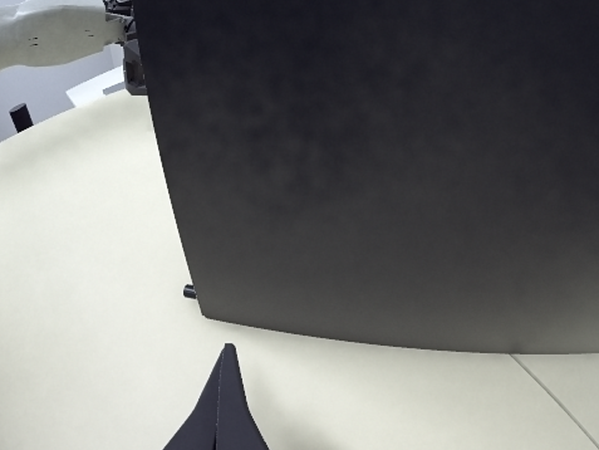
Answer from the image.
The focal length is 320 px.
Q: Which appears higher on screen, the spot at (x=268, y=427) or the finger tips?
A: The finger tips.
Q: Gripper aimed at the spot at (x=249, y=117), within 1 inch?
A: No.
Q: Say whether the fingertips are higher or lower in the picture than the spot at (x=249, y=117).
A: Lower.
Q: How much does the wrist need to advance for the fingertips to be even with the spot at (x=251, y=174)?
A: 1.3 inches.
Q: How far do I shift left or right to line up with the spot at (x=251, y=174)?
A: 0.3 inches right.
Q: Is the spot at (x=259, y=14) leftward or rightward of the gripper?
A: Right.
